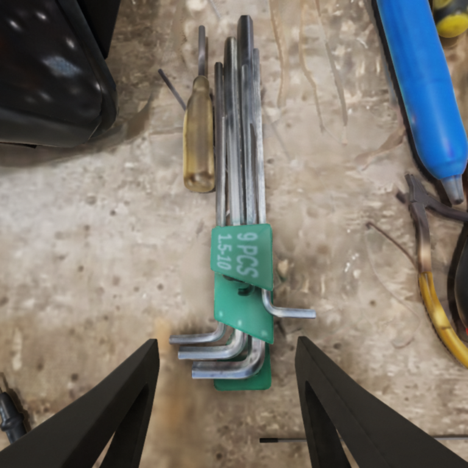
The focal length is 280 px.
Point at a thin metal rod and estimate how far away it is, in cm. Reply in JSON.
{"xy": [169, 83], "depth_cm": 19.6}
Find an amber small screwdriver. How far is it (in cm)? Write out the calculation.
Position in the image: (199, 111)
Opposite edges: (186, 108), (212, 108)
Apparent size = 212 - 186 = 26 px
Real size ≈ 1.7 cm
Distance from the camera = focal length · real size / apparent size = 280 · 1.7 / 26 = 18.3 cm
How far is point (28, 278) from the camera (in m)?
0.185
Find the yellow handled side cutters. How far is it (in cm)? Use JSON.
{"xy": [461, 354], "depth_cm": 16.7}
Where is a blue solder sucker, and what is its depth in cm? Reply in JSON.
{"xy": [448, 131], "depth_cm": 16.4}
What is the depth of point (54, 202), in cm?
19.1
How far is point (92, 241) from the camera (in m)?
0.188
